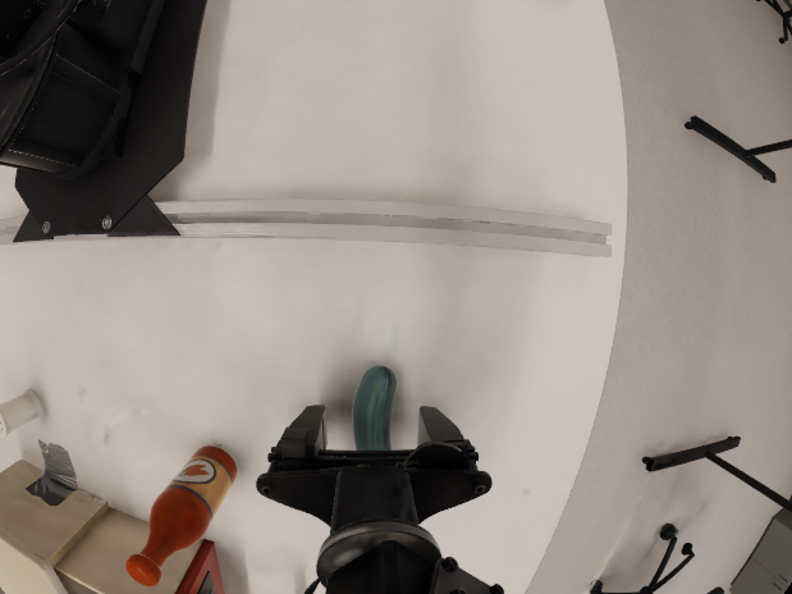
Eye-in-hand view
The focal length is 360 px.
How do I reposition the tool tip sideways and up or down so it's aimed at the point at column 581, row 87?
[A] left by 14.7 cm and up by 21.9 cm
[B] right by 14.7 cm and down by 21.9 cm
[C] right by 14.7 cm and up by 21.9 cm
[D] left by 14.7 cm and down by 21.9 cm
C
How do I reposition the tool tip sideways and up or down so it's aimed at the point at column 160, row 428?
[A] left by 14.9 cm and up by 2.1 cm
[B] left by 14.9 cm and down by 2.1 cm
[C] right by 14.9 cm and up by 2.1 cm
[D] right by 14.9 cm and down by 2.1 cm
B
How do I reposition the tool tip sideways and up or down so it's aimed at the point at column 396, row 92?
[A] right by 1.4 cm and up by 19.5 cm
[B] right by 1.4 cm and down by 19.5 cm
A
